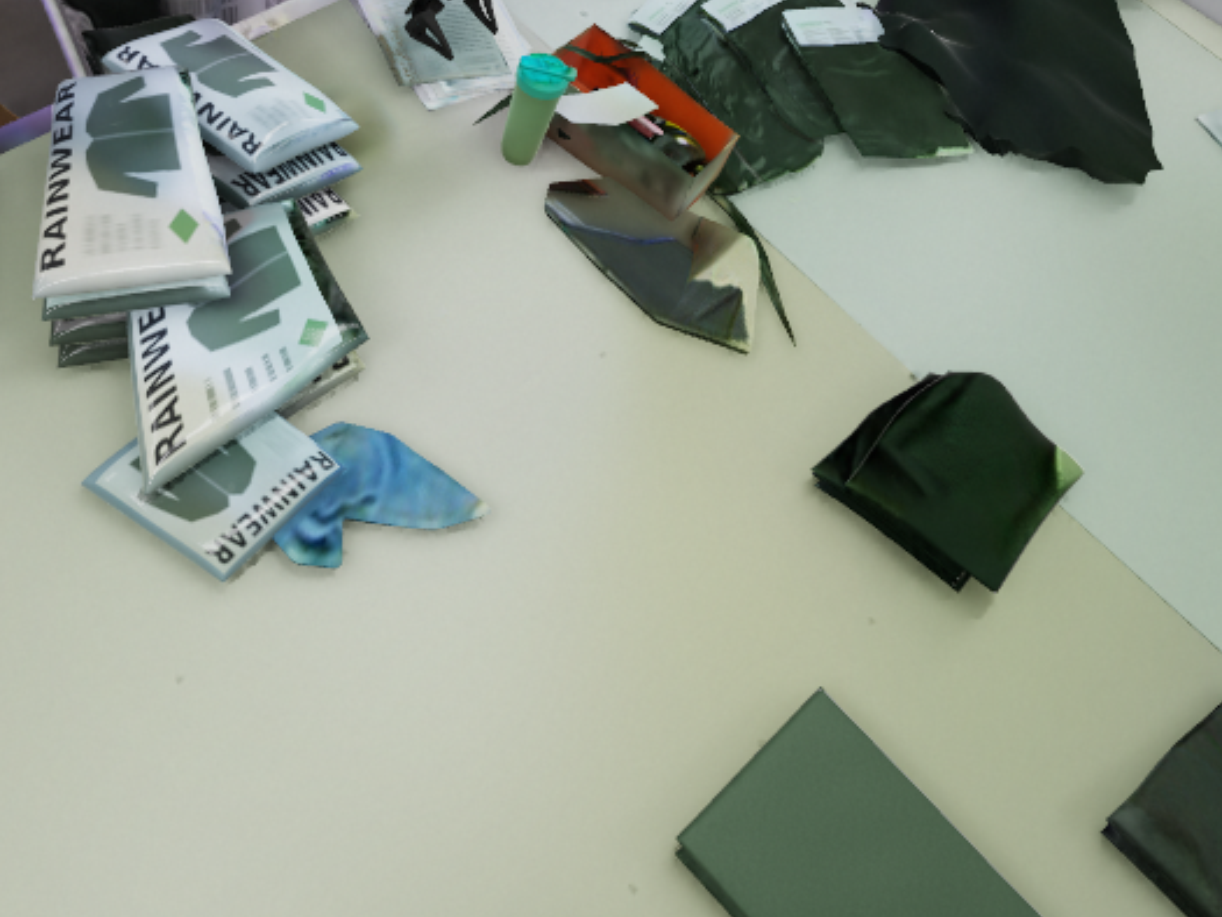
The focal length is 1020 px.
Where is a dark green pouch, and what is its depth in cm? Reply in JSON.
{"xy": [906, 124], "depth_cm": 179.1}
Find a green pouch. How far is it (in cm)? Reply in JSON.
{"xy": [685, 33], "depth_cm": 178.6}
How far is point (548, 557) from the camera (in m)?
1.323
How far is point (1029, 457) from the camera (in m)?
1.444
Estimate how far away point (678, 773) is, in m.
1.224
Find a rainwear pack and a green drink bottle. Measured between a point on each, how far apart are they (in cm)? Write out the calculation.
Rainwear pack: pixel (189, 389), depth ≈ 121.2 cm
Green drink bottle: pixel (520, 126), depth ≈ 153.7 cm
Gap in the image plane ≈ 58.0 cm
Depth gap = 153.7 - 121.2 = 32.5 cm
Distance = √(gap in the image plane² + depth gap²) = √(58.0² + 32.5²) = 66.5 cm
